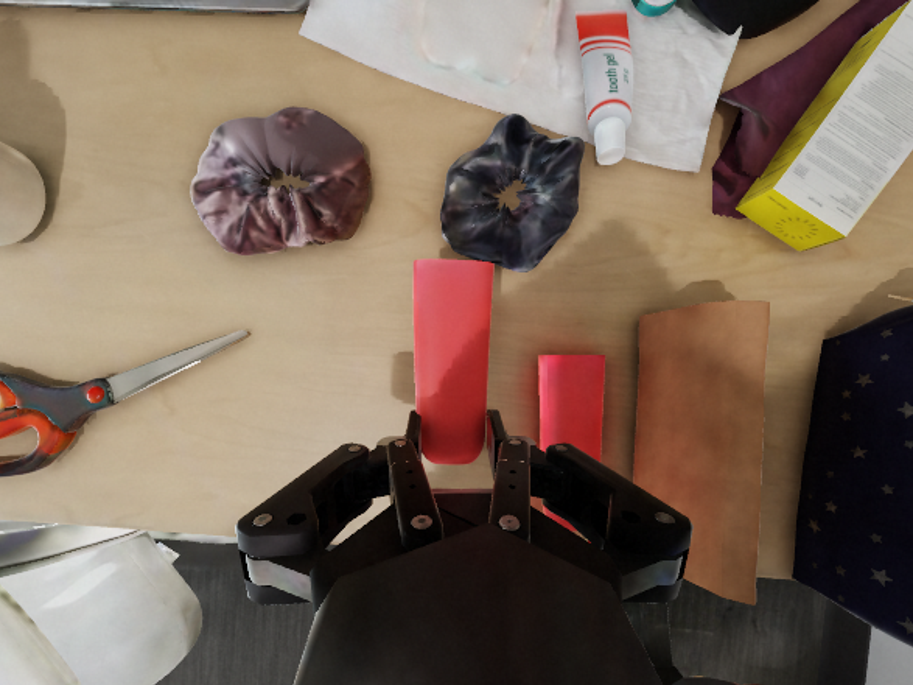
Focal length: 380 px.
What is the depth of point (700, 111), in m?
0.249
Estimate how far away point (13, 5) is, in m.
0.248
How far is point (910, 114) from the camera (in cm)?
21.6
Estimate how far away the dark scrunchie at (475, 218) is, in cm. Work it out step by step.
Actual span ≈ 8.6 cm
Edges: (449, 169), (573, 216)
Span in the image = √((573 − 449)² + (216 − 169)²) = 133 px
Depth = focal length × actual span / span in the image = 380 × 8.6 / 133 = 24.6 cm
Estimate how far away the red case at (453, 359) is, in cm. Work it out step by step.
Actual span ≈ 10.5 cm
Edges: (453, 260), (453, 465)
Span in the image = 465 − 260 = 205 px
Depth = focal length × actual span / span in the image = 380 × 10.5 / 205 = 19.5 cm
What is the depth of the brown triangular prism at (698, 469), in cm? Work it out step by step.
Actual span ≈ 16.0 cm
Edges: (694, 583), (705, 303)
Span in the image = √((705 − 694)² + (583 − 303)²) = 280 px
Depth = focal length × actual span / span in the image = 380 × 16.0 / 280 = 21.7 cm
